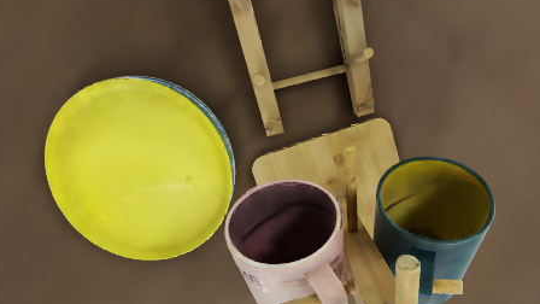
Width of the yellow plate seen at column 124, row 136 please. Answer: ~188 millimetres
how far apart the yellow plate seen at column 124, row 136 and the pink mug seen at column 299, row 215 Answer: ~212 millimetres
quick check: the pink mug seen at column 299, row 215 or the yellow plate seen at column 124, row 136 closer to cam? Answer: The pink mug
